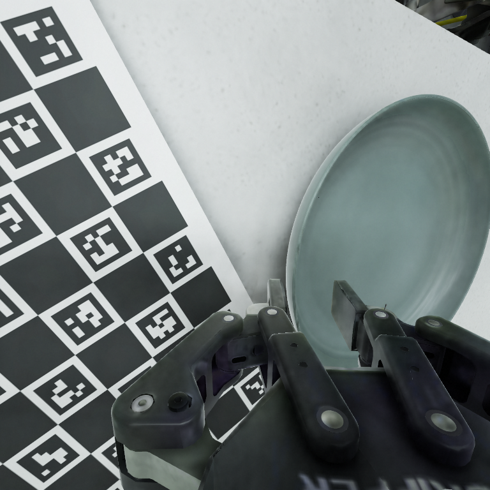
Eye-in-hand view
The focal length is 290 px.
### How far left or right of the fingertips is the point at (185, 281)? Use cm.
7.2 cm left.

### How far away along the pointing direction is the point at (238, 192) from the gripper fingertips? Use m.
0.047 m.

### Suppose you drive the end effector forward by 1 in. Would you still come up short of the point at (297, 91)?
Yes.

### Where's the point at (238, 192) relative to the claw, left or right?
Left.

